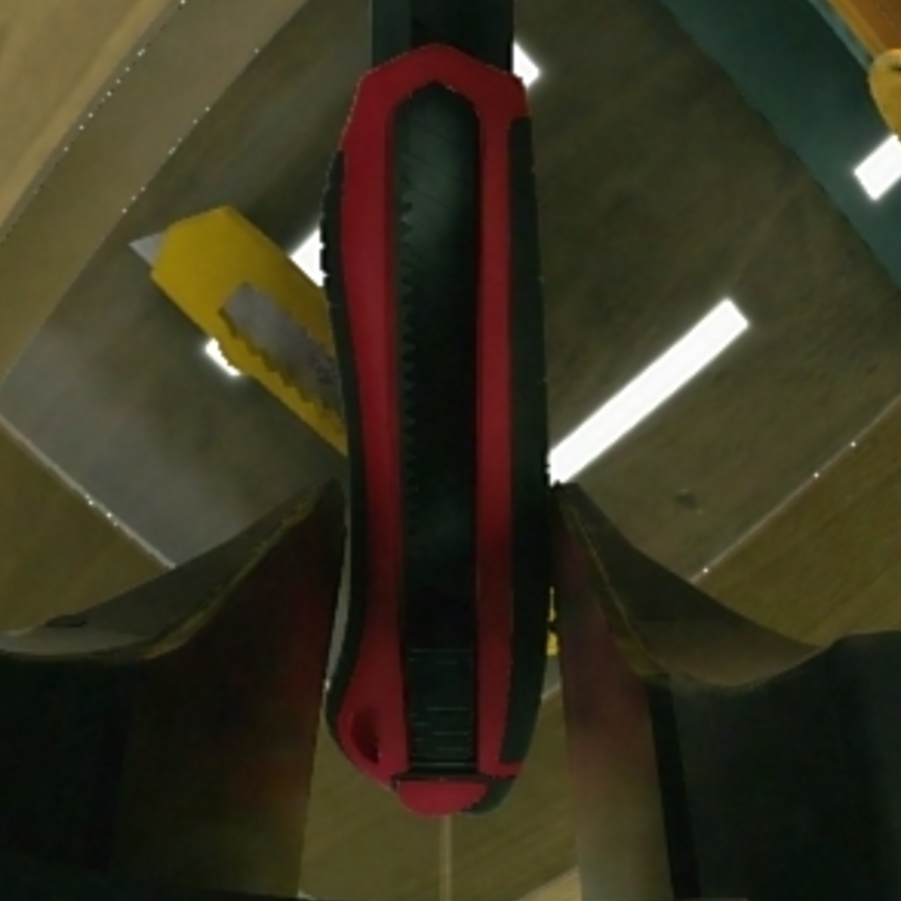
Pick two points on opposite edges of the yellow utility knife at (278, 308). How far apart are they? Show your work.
True size ≈ 2.5 cm
Edge pixels: (224, 362), (310, 277)
Apparent size = √((310 − 224)² + (362 − 277)²) = 121 px
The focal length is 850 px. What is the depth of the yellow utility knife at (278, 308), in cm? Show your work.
Depth = focal length × true size / apparent size = 850 × 2.5 / 121 = 17.6 cm
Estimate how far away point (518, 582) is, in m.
0.138
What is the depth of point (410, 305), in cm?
12.8
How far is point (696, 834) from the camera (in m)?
0.053
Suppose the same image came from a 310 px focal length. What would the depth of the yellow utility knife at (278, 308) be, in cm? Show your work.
Depth = focal length × true size / apparent size = 310 × 2.5 / 121 = 6.4 cm
